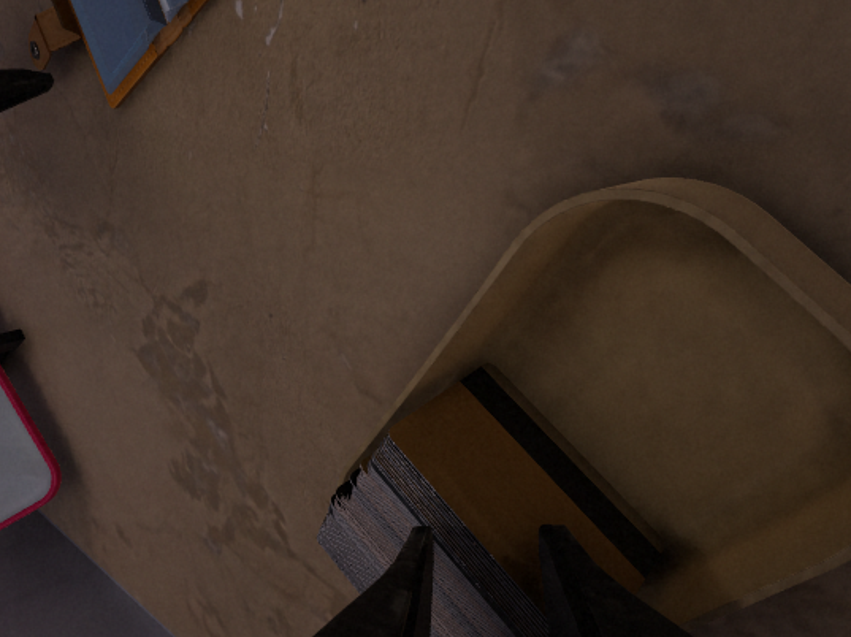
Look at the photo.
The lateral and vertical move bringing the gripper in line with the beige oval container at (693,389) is 0.06 m to the right and 0.05 m up.
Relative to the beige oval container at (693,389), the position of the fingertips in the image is lower.
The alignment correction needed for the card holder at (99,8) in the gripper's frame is 0.18 m to the left and 0.22 m up.
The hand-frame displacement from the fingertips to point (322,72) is 0.06 m to the left, 0.17 m up and 0.07 m forward.
